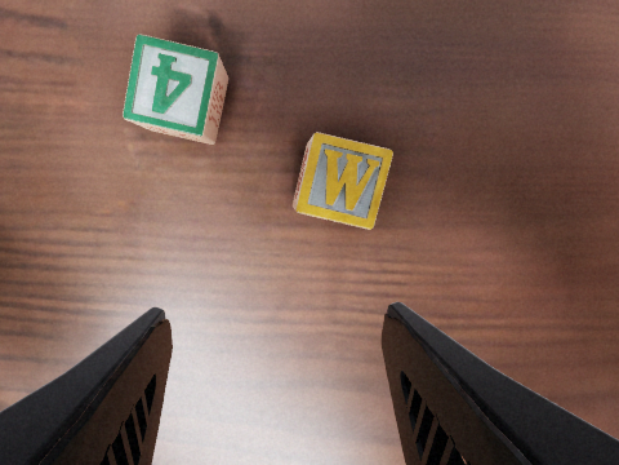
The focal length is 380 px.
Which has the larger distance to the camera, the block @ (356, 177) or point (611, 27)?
Point (611, 27)
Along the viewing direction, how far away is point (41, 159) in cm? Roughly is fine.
~15 cm
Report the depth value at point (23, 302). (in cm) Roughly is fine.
~16 cm
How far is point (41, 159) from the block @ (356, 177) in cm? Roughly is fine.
~13 cm
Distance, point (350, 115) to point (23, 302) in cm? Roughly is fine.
~17 cm
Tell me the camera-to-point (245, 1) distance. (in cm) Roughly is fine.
~16 cm
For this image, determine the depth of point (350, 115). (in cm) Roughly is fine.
~17 cm
